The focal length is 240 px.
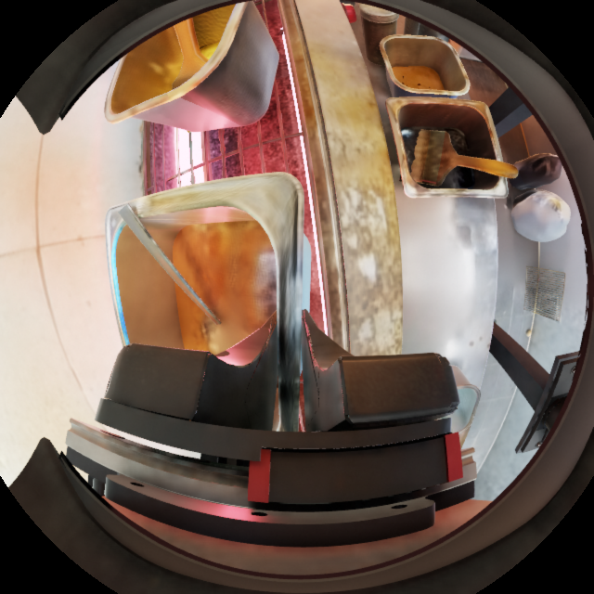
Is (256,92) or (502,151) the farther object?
(502,151)

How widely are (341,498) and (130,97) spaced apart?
0.28 meters

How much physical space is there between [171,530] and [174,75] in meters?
0.31

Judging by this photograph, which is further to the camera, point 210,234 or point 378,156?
point 378,156

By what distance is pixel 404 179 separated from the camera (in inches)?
10.86

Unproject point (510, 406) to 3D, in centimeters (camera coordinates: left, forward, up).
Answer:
(-150.5, 106.9, -77.3)

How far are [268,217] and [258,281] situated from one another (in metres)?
0.08

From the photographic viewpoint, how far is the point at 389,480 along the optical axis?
2.4 cm

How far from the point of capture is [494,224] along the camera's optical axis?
324 mm

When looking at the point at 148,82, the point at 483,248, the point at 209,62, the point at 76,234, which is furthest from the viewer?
the point at 483,248

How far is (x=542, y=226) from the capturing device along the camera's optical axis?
61.1 centimetres

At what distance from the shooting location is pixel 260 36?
104 millimetres

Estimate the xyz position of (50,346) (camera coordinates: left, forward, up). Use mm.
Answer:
(287, 167, -58)

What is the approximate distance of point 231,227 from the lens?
0.17m

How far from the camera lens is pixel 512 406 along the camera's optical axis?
1.04 metres

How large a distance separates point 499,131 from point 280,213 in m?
0.66

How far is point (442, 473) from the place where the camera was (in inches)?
0.92
